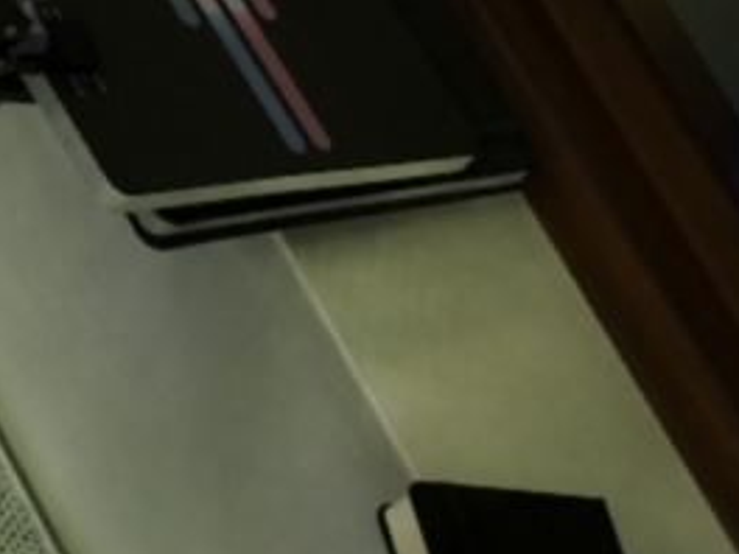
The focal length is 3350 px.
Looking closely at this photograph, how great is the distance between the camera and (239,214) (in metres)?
1.221

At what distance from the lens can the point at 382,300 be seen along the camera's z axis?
4.145 feet

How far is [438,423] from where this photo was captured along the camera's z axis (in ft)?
4.067

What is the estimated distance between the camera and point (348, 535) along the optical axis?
1.243 m

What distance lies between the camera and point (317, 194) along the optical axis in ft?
4.102

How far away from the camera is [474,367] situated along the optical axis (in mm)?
1270

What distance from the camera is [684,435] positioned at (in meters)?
1.304

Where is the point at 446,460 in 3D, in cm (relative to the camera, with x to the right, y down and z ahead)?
(2.8, 6.7, 123.0)

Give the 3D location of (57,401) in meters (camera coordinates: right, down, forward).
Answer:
(-0.126, 0.050, 1.350)

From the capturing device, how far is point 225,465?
1.285m

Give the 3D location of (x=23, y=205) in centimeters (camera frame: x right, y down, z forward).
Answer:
(-13.9, -2.9, 135.0)

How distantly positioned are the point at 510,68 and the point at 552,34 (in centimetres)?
5.2

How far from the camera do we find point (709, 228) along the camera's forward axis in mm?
1357

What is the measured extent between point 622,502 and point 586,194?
0.138m
